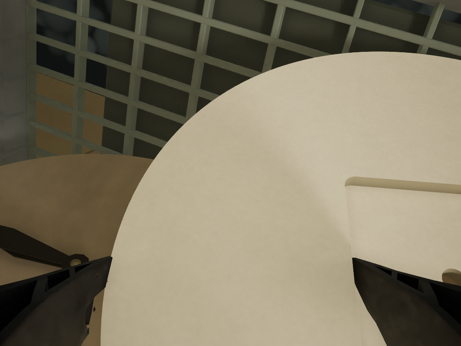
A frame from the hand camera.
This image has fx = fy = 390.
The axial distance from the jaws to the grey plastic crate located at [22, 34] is 16.7 cm.
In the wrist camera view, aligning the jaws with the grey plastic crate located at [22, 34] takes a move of 13.9 cm to the left and 8.2 cm up.
